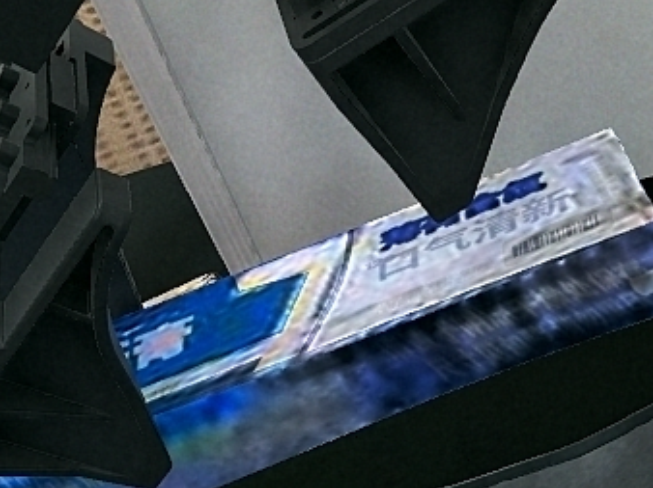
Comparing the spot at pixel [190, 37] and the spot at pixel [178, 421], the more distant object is the spot at pixel [190, 37].
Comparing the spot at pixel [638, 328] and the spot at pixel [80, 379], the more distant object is the spot at pixel [638, 328].
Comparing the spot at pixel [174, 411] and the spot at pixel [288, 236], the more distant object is the spot at pixel [288, 236].
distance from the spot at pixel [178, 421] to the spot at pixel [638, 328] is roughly 25.6 cm
